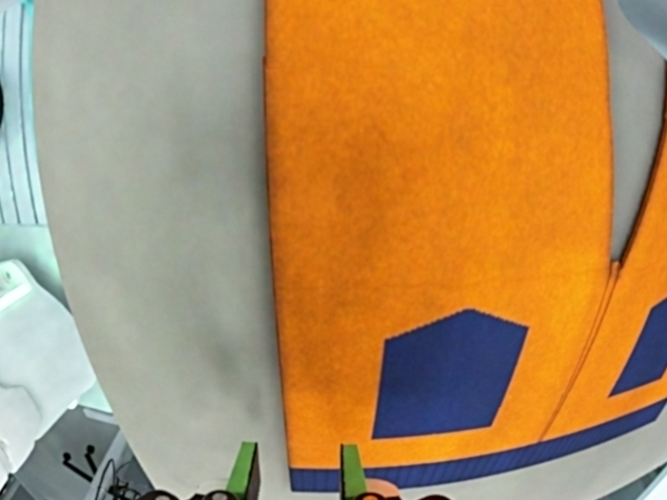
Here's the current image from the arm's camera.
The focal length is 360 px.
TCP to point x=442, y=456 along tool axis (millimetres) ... 35
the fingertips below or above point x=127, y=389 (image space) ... below
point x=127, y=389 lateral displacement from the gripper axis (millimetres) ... left: 96
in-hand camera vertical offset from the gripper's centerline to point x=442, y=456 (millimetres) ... down: 27
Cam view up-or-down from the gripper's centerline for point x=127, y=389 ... up
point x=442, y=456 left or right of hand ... right
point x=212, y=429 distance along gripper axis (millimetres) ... 33
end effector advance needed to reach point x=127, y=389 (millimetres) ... 25
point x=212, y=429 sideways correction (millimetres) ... left: 51
